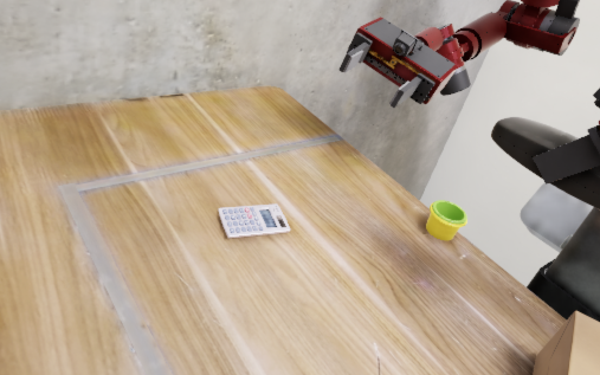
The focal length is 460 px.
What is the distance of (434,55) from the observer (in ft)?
2.355

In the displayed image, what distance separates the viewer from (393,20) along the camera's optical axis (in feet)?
3.580

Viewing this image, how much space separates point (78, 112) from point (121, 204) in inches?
9.47

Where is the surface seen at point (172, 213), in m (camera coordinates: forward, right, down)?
(0.594, -0.166, 0.033)

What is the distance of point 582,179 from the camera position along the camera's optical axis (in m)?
0.434

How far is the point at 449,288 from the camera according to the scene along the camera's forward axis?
0.601 m

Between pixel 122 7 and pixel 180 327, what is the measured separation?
1.699 ft

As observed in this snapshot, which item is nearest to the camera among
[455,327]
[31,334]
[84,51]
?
[31,334]

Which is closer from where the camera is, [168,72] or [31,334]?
[31,334]

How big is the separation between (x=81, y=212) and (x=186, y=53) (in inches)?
15.26

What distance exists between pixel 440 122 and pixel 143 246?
119.0cm

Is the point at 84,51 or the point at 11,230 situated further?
the point at 84,51

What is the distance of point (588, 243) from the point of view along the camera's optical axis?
0.743m

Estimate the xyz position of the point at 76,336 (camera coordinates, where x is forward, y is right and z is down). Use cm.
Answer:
(43.1, -20.9, 13.9)

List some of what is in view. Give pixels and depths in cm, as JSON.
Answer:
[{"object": "small yellow green container", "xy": [438, 230], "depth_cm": 67.0}, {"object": "white pocket calculator", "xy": [253, 225], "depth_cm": 60.0}]

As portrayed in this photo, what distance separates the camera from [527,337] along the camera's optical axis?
564 mm

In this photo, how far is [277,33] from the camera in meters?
0.917

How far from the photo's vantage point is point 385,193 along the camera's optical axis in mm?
745
